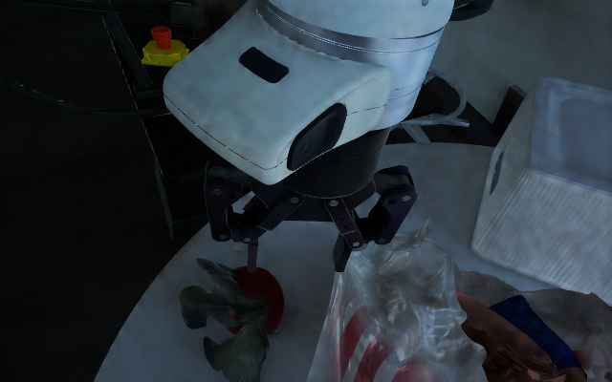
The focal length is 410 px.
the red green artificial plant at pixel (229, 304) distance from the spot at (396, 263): 185 mm
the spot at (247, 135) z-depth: 150 mm
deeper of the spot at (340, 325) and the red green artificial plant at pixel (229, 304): The red green artificial plant at pixel (229, 304)
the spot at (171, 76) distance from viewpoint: 166 mm
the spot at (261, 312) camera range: 455 mm
